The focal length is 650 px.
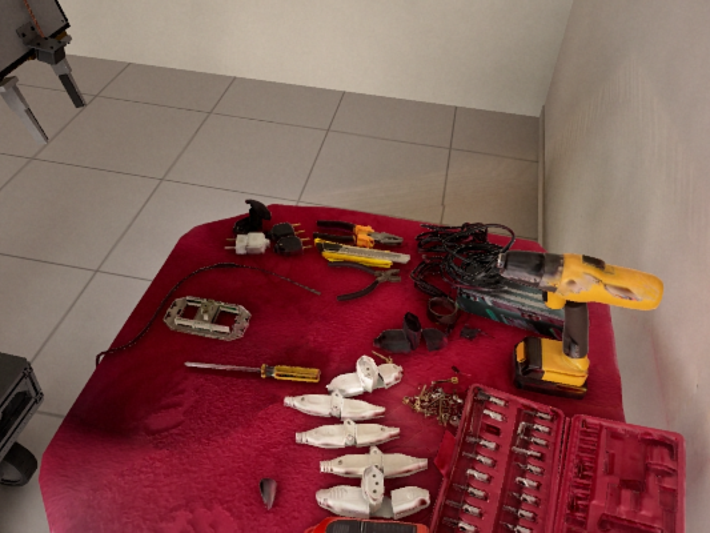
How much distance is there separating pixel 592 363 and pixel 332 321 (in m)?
0.369

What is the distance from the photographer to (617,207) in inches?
55.52

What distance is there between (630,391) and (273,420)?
643mm

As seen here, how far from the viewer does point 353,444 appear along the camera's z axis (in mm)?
787

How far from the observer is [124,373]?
2.786 feet

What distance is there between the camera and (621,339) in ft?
3.974

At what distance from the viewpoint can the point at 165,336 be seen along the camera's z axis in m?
0.900

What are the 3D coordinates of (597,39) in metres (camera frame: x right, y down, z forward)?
(0.745, -0.698, 2.000)

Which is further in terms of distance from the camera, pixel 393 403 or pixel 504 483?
pixel 393 403

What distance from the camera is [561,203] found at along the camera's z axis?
2098 mm

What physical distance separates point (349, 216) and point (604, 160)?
81.7 cm

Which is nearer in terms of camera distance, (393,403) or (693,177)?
(393,403)

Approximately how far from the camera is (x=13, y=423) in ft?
4.507

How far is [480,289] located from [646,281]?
23.9cm

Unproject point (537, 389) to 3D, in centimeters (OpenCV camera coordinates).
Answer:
(24.1, 16.3, 85.9)

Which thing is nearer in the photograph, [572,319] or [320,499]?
[320,499]

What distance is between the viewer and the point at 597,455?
77.1cm
